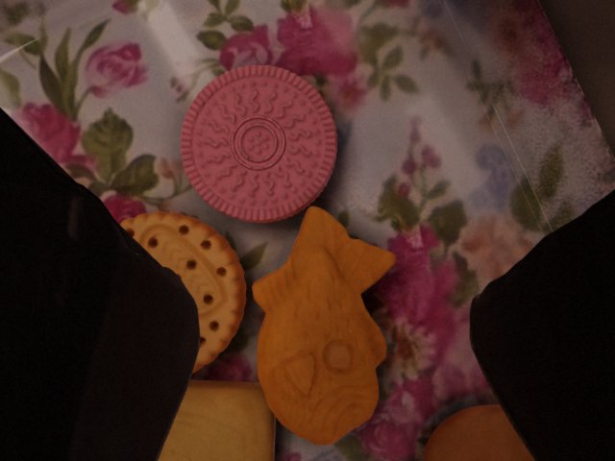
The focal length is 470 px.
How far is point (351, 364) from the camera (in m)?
0.13
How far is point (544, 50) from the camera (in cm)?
13.1
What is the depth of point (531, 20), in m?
0.13
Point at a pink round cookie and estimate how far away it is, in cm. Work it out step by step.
Pixel: (253, 123)
Endpoints: (182, 124), (334, 162)
Apparent size = sqrt((334 - 182)**2 + (162 - 124)**2) = 157 px
True size ~ 4.5 cm
Depth = focal length * true size / apparent size = 470 * 4.5 / 157 = 13.5 cm
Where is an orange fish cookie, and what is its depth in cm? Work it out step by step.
Pixel: (326, 326)
Endpoints: (307, 439), (329, 214)
Apparent size = sqrt((329 - 307)**2 + (439 - 214)**2) = 226 px
True size ~ 6.1 cm
Depth = focal length * true size / apparent size = 470 * 6.1 / 226 = 12.7 cm
